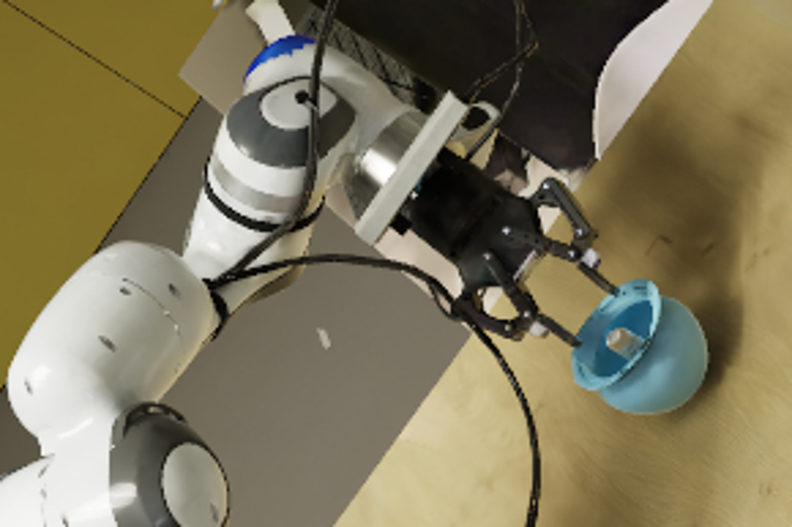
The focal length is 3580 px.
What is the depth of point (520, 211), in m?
2.877
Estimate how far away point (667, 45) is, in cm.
352.0
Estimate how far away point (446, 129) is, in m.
2.810
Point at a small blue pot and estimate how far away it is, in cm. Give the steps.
Location: (662, 329)
Endpoints: (608, 403), (677, 300)
Size in the image = sqrt((677 - 608)^2 + (403 - 300)^2) = 124 px
Physical size: about 9.9 cm
Distance = focal length * physical size / size in the image = 3580 * 9.9 / 124 = 285.8 cm
